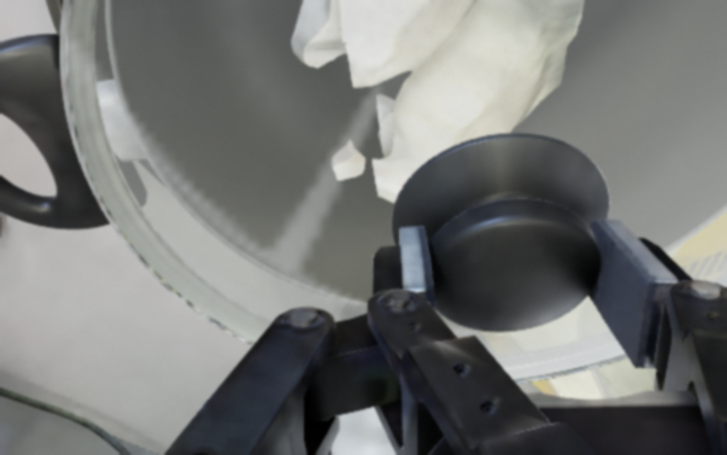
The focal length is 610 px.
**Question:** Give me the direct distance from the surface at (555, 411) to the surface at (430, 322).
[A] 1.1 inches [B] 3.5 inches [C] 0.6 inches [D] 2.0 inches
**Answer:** [A] 1.1 inches

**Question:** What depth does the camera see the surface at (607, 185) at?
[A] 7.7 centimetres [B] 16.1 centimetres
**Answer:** [B] 16.1 centimetres

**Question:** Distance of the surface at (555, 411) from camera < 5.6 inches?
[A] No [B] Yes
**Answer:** [B] Yes

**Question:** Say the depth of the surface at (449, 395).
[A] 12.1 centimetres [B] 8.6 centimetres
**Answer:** [B] 8.6 centimetres

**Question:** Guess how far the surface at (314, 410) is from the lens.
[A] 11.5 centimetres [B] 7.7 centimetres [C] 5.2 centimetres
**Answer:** [A] 11.5 centimetres

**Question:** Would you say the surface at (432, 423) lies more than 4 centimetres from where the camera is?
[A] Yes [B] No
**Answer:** [A] Yes

